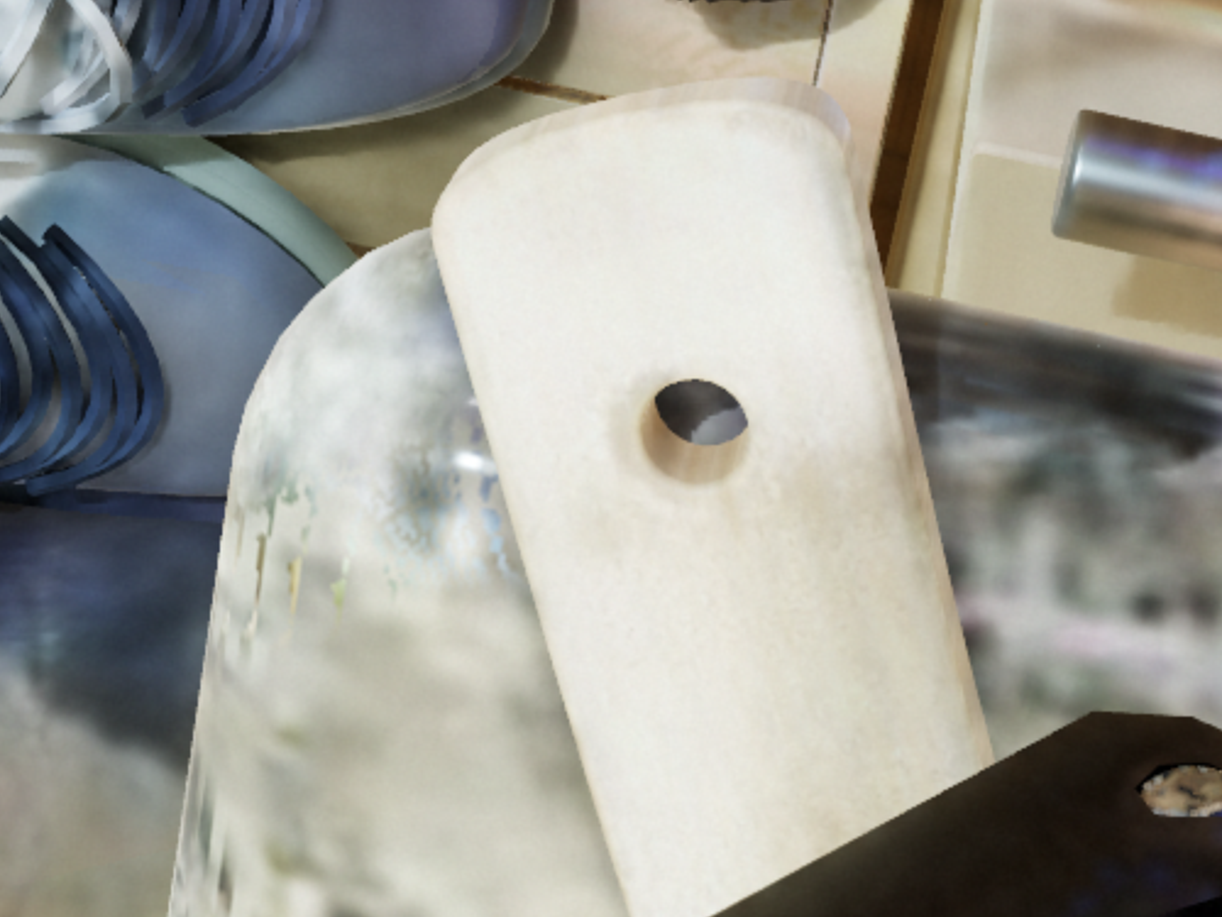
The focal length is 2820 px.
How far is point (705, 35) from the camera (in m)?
0.600
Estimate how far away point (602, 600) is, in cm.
18.1
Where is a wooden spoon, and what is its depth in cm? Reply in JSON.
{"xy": [763, 707], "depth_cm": 18.3}
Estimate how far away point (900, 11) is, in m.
0.596
